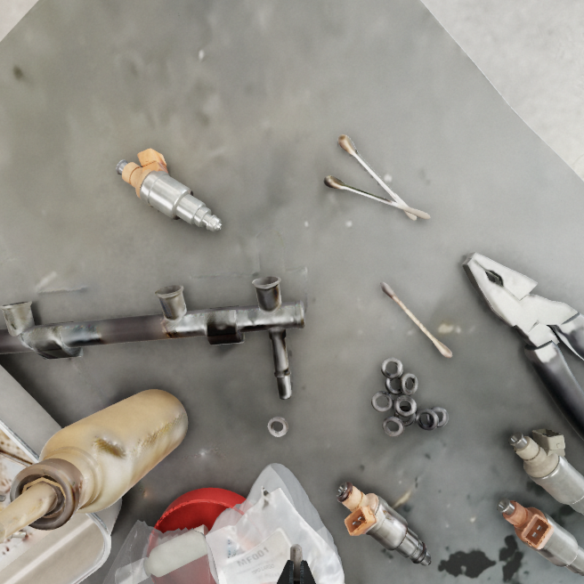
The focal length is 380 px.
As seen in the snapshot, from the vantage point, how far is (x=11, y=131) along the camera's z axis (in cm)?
27.7

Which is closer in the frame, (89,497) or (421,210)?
(89,497)

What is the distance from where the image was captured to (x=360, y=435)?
0.257m

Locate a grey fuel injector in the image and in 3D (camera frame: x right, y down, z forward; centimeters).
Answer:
[552, 460], at (16.2, 10.5, 22.4)

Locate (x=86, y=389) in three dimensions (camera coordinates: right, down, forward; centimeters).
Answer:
(-15.0, 7.2, 27.7)

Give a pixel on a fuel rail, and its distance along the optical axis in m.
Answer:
(162,327), 0.248 m

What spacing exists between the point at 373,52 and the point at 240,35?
88 millimetres

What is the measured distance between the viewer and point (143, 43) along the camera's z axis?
0.265 m

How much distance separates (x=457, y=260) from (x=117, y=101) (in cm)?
25.5

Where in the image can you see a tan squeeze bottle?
(145, 432)

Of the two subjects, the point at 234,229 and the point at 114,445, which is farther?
the point at 234,229

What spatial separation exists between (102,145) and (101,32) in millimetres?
75

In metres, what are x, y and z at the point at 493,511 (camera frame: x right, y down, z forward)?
(0.140, 0.152, 0.249)

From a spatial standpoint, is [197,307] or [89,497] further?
[197,307]

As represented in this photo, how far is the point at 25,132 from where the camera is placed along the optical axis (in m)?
0.276

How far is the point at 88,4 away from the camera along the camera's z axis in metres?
0.268

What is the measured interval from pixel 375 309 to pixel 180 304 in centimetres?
12.9

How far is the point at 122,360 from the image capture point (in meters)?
0.274

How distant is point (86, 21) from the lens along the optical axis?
0.268 meters

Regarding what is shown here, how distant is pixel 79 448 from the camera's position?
183mm
